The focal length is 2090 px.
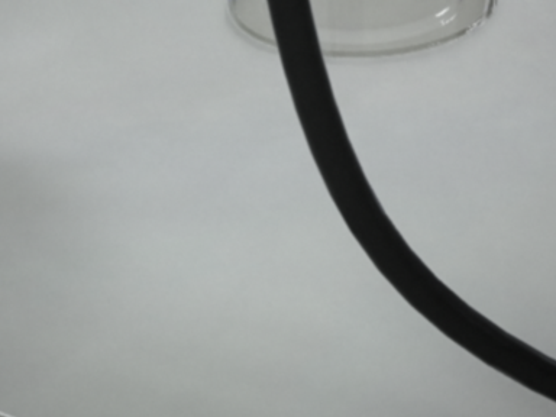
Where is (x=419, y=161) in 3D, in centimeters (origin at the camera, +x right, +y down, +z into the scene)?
(3.3, -1.1, 48.4)

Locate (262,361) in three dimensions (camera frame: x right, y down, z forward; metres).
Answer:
(-0.003, 0.030, 0.415)

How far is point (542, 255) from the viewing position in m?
0.445

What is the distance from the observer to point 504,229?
456 mm

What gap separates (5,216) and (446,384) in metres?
0.119

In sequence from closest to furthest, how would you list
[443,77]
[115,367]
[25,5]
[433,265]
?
[115,367]
[433,265]
[443,77]
[25,5]

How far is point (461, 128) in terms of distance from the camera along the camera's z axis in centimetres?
49.8

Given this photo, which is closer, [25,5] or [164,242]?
[164,242]

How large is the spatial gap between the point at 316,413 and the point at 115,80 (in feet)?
0.516

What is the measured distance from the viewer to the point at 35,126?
509mm

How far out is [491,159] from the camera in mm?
483

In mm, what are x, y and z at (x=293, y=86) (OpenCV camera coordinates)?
(2, -20, 334)

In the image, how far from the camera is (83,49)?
21.52 inches

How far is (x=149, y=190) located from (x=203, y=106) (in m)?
0.043

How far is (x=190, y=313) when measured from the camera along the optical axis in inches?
16.98

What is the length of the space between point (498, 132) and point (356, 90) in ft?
0.136

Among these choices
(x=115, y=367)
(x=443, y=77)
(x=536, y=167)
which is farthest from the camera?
(x=443, y=77)

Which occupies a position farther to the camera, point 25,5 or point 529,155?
point 25,5

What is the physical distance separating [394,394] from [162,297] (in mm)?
60

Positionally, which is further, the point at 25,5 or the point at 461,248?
the point at 25,5

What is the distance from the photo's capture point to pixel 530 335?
41.9cm

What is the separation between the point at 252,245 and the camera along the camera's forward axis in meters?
0.454
